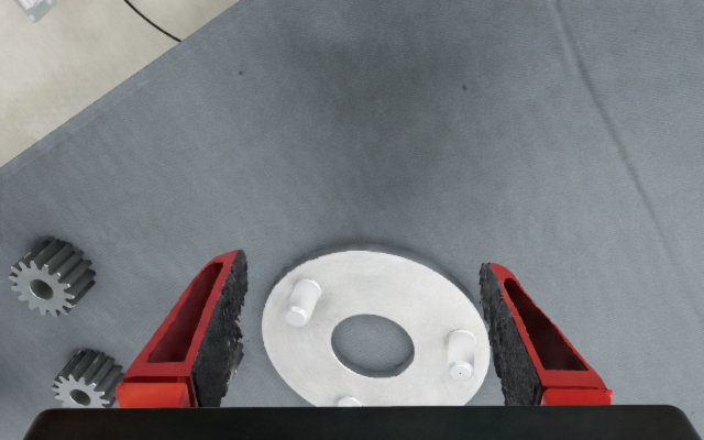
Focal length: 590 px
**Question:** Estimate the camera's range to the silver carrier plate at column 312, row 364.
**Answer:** 14.6 in

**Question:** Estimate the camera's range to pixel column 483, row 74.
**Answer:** 10.6 in

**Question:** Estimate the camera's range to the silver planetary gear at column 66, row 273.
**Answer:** 14.2 in

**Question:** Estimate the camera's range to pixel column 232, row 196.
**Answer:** 13.0 in

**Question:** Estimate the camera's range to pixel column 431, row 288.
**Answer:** 12.8 in

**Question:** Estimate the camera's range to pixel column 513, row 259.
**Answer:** 12.4 in

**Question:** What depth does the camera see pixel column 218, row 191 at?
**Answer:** 13.0 in

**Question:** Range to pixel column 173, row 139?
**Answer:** 12.5 in

